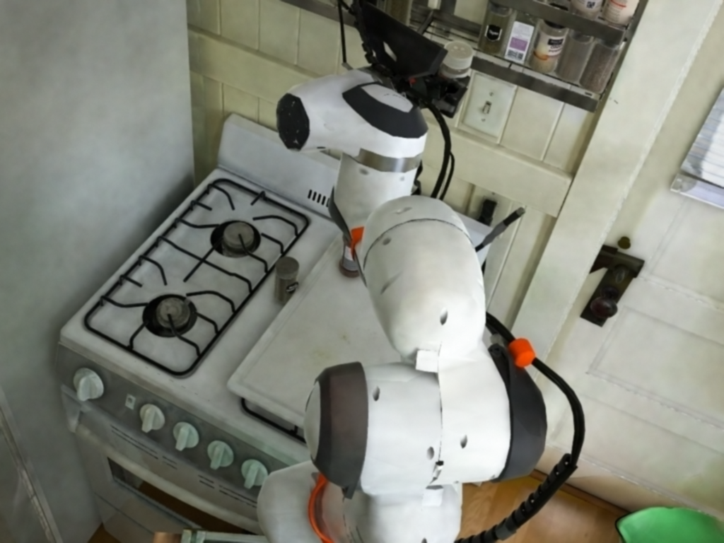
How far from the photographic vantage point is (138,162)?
1.63m

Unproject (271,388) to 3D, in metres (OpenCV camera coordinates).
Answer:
(-0.155, 0.200, 1.453)

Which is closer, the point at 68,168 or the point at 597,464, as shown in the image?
the point at 68,168

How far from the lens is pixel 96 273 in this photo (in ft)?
5.41

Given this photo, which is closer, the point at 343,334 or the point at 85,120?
the point at 85,120

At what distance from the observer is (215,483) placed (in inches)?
60.80

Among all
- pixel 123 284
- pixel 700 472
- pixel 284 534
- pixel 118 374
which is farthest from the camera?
pixel 700 472

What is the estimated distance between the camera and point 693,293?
175.9 cm

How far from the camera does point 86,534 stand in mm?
2149

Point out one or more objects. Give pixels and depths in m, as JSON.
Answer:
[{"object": "knob", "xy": [150, 417], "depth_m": 1.480}, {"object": "burner grate", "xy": [209, 186], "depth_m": 1.762}]

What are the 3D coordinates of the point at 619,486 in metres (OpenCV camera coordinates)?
(0.711, 0.594, 2.354)

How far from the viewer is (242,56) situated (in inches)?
64.96

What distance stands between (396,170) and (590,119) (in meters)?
0.57

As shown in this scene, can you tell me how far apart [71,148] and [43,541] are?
0.99 meters

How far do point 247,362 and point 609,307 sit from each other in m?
0.79

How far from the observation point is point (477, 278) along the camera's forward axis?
76.2 centimetres

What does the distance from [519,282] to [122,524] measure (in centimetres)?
109.8

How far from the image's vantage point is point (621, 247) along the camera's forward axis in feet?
5.66
